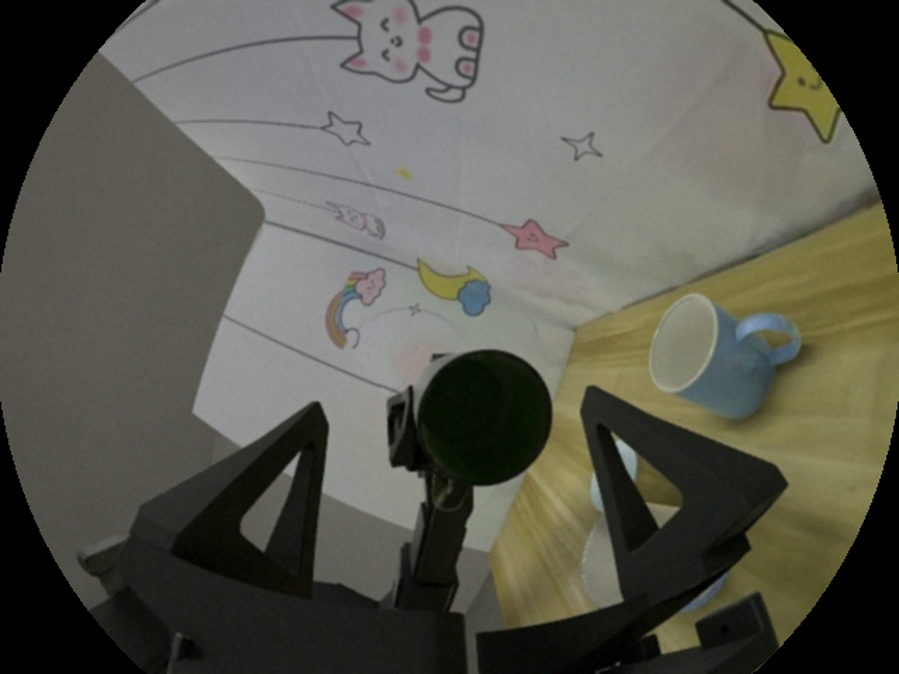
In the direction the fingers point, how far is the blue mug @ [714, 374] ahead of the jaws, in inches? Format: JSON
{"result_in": 1.3}
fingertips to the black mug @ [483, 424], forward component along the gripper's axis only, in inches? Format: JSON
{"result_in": 4.0}
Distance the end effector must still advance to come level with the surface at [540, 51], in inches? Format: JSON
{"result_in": 5.8}
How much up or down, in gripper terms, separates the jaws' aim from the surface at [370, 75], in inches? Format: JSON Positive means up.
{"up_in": 7.0}
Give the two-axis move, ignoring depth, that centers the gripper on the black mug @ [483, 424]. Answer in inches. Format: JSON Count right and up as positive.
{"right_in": 1.2, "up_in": -4.7}
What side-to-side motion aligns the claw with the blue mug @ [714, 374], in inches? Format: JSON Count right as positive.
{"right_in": 7.1}
